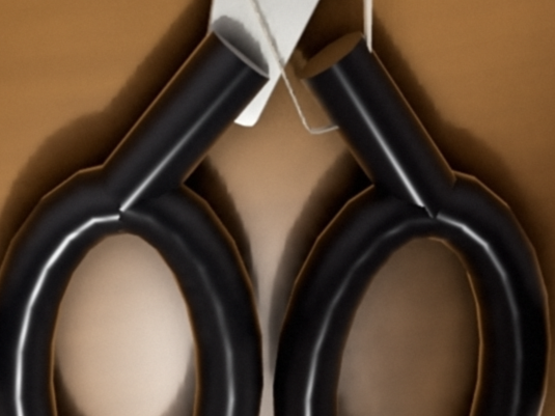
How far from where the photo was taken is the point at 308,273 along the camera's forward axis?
10.8cm

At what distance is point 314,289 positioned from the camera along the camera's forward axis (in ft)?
0.352

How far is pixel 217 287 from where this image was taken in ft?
0.345

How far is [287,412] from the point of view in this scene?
112 mm

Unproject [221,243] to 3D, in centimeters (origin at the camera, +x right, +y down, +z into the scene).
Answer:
(-0.6, 0.4, 10.5)

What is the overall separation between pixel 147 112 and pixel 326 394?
3.8cm

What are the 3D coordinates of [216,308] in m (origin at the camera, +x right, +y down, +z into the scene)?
(-0.007, 0.011, 0.106)

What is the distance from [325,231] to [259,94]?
0.057 ft

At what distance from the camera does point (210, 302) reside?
4.16 inches

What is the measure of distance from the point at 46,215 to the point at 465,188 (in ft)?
0.149

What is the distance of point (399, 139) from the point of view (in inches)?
4.01

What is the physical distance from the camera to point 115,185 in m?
0.101

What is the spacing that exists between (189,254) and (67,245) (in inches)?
0.52

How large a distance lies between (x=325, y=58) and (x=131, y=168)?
2.3cm

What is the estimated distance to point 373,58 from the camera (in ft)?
0.330

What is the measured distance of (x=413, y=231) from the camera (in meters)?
0.106

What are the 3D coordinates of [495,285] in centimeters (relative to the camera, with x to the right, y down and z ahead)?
(2.4, 0.9, 10.9)
